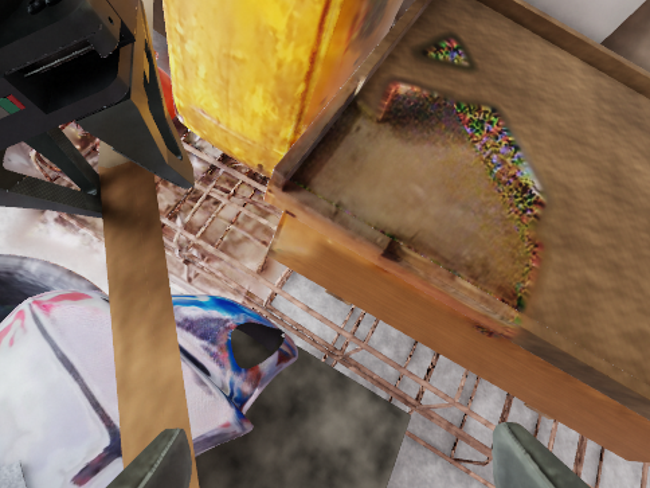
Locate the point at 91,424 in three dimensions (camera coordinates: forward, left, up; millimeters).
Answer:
(316, 189, -145)

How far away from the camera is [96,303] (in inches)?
14.57

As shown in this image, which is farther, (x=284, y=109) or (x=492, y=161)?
(x=284, y=109)

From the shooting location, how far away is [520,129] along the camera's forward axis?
414 millimetres

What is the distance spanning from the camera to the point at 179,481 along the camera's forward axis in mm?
90

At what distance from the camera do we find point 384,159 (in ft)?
1.14

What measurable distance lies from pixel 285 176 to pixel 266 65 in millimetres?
180

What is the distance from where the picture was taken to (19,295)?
18.55 inches

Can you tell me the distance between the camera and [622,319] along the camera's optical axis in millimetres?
350

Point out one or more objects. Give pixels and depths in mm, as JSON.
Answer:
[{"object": "rusty rebar grid", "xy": [386, 387], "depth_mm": 621}, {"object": "brown wooden furniture", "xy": [563, 178], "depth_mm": 402}]

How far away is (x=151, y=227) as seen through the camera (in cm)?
18.6

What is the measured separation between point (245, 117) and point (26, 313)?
12.23 inches

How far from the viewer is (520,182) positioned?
15.06 inches

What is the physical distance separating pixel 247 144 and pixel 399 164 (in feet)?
0.83

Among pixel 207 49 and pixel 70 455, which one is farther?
pixel 207 49

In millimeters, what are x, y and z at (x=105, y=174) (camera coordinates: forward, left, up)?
(199, 114, 37)

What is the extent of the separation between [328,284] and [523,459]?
340 millimetres

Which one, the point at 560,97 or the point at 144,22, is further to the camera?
the point at 560,97
